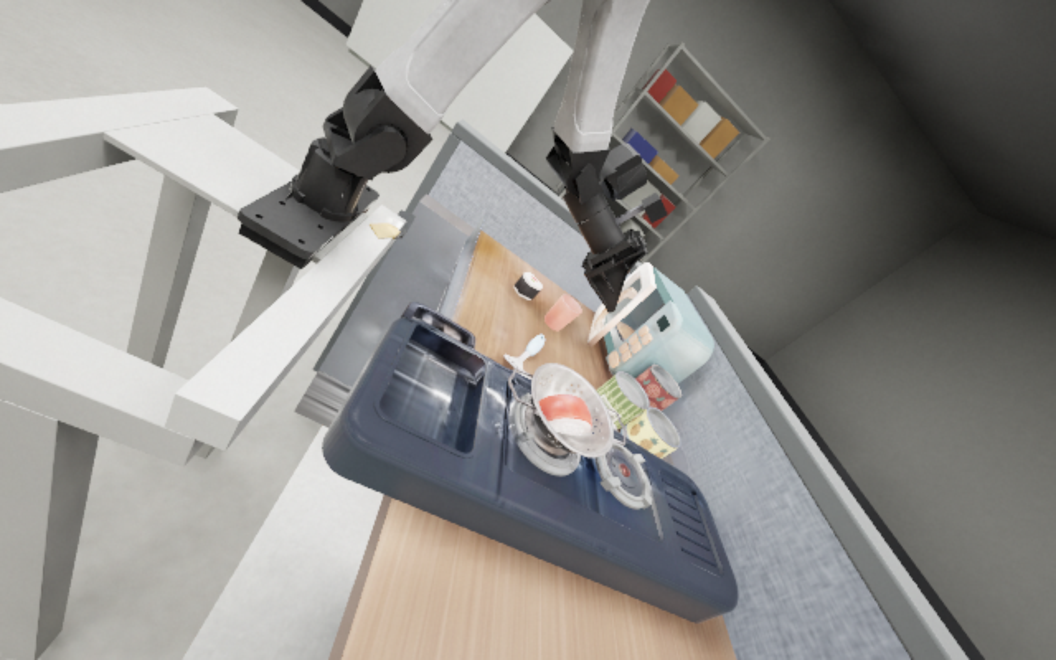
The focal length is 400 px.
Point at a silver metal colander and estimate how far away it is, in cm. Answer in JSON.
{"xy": [594, 401], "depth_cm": 40.4}
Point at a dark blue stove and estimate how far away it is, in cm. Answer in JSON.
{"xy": [466, 431], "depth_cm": 36.1}
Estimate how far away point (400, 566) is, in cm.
26.6
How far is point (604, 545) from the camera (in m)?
0.335
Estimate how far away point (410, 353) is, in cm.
38.3
